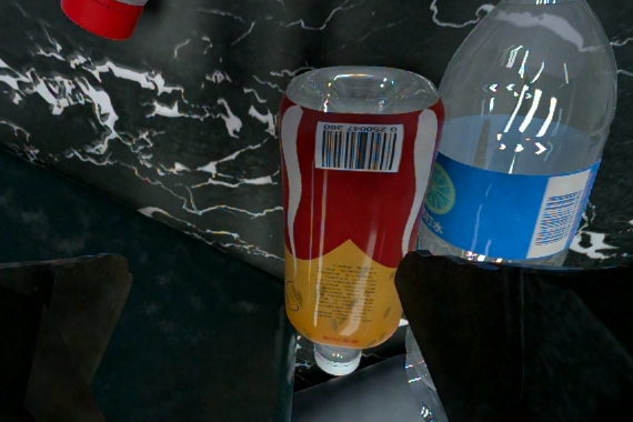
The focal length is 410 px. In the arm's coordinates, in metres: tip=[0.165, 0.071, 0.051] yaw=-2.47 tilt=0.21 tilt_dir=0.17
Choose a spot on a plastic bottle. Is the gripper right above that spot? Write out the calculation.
Plastic bottle: pixel (353, 121)
Where the gripper would land: (289, 157)
Offset right in the image ≈ 0.023 m
Offset up in the image ≈ 0.020 m
Image right, in the arm's axes = (cos(yaw), sin(yaw)) = (cos(-2.47), sin(-2.47)) = (-0.783, -0.622)
Image up, in the arm's axes = (-sin(yaw), cos(yaw)) = (0.622, -0.783)
Move = offset right × image right + offset up × image up = 0.023 × (-0.783, -0.622) + 0.020 × (0.622, -0.783) = (-0.006, -0.030) m
Target = tip + move = (0.165, 0.071) + (-0.006, -0.030) = (0.159, 0.041) m
Distance to move = √((-0.006)² + (-0.030)²) = 0.031 m
Lined up (within 0.02 m)? 0.031 ≥ 0.02, so no
